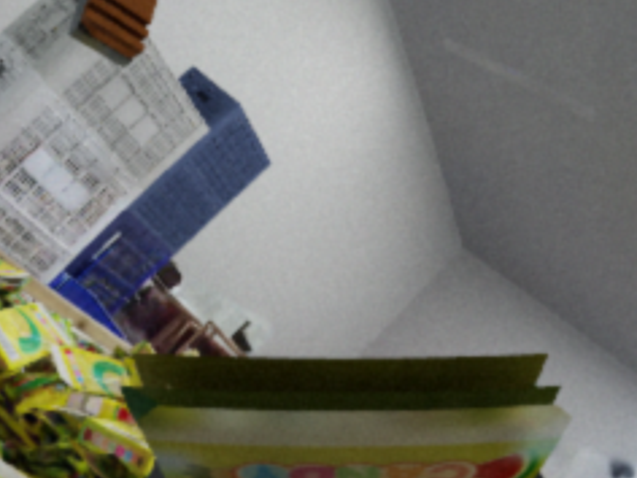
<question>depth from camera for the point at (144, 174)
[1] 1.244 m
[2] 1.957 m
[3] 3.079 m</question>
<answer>2</answer>
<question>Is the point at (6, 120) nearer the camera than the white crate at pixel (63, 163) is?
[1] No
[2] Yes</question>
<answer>2</answer>
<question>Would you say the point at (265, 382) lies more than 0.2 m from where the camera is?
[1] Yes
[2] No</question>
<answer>2</answer>
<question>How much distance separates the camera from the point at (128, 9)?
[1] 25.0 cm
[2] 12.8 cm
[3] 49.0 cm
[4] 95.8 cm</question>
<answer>2</answer>
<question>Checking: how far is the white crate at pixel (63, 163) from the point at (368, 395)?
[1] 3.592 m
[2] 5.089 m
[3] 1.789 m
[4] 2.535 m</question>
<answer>3</answer>
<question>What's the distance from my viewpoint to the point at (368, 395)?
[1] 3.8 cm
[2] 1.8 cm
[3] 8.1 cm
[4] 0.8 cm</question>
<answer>3</answer>
